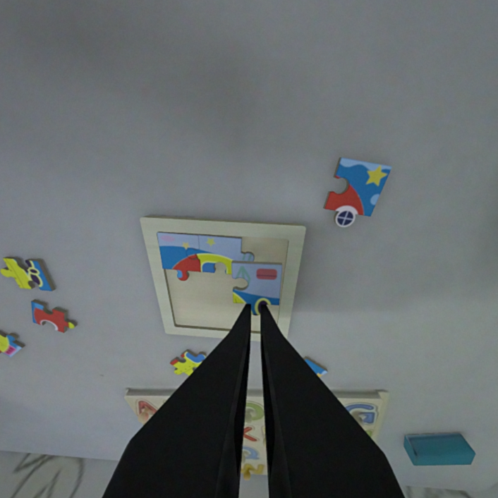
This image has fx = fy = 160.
Question: Where do I need to move, side to side and up and down, to be pointing at the blue block? Answer in a sentence.
Answer: Move 21.2 cm to the right and 19.9 cm down to align with the blue block.

